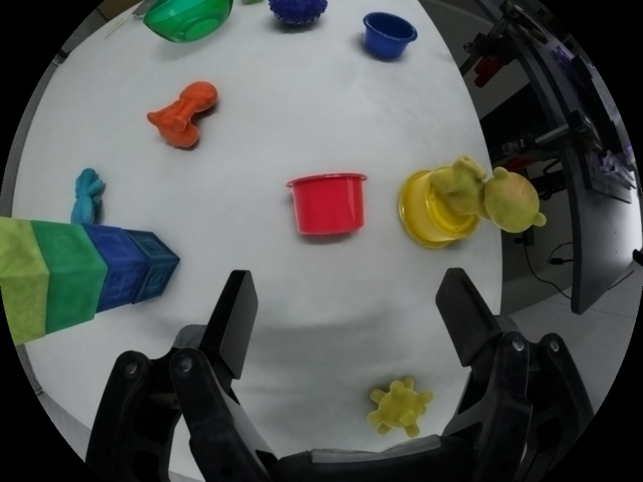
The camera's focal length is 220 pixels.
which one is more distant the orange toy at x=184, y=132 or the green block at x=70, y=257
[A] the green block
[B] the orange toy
[B]
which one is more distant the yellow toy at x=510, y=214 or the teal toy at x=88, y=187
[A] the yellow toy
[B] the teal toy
[B]
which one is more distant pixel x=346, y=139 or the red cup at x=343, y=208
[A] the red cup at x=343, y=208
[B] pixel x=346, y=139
[B]
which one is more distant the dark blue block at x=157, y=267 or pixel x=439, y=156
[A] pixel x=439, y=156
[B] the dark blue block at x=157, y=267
[A]
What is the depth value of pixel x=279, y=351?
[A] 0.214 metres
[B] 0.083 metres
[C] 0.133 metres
[A]
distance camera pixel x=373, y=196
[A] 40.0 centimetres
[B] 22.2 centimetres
[B]
